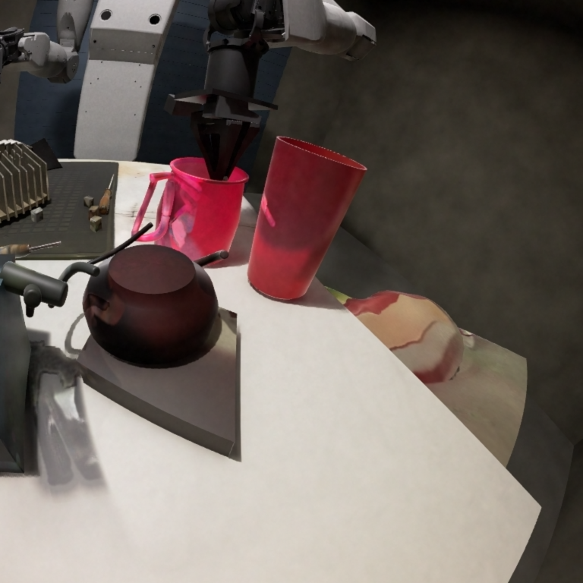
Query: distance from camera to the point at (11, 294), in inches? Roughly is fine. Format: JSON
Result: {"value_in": 5}
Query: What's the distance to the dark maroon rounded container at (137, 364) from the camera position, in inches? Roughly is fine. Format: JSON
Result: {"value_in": 7}
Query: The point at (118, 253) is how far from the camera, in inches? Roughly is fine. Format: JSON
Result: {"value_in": 8}
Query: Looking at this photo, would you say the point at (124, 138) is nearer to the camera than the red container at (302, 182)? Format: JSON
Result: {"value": false}
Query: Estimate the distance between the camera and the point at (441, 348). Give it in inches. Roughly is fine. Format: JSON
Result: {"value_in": 20}
